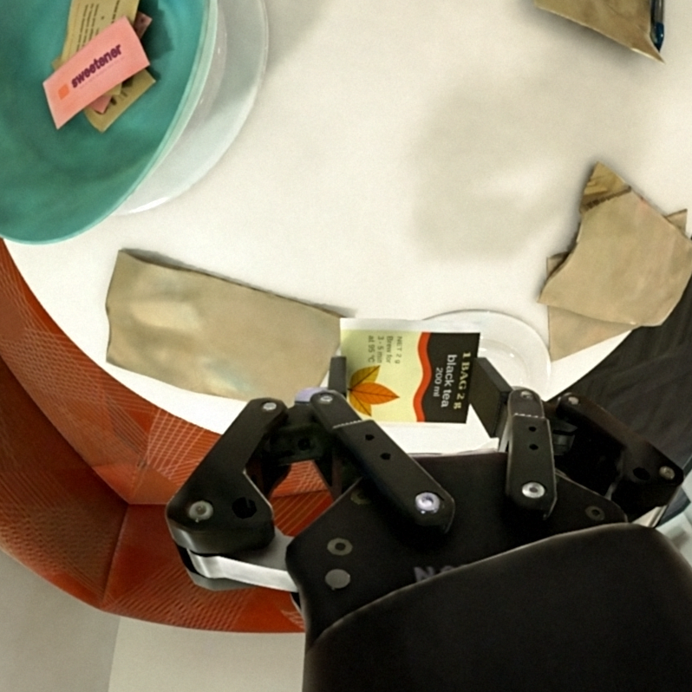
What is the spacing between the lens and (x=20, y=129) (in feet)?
0.41

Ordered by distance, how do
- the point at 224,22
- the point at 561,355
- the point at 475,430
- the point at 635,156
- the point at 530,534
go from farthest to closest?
the point at 475,430
the point at 561,355
the point at 635,156
the point at 224,22
the point at 530,534

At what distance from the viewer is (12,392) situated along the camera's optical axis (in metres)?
0.61

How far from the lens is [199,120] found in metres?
0.16

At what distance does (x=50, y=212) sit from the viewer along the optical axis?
0.442 ft

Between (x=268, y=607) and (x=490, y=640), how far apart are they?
857 mm

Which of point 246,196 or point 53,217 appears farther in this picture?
point 246,196

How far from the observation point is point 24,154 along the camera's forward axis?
0.13 meters

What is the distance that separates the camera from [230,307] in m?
0.23

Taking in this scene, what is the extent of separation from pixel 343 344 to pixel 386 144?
0.375ft

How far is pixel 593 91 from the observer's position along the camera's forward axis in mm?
155

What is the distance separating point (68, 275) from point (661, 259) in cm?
46.6

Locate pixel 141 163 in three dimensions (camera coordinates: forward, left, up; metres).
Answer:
(0.148, 0.104, 0.090)

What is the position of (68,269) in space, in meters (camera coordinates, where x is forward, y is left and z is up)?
(0.206, 0.201, 0.050)

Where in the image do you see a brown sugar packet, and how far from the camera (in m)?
[119,3], 0.095 m

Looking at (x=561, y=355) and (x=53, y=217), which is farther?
(x=561, y=355)

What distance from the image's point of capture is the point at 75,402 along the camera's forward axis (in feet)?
2.14

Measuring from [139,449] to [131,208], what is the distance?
73.1 centimetres

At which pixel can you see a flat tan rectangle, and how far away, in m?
(192, 339), 0.235 m

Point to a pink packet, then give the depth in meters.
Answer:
(101,74), 0.115 meters
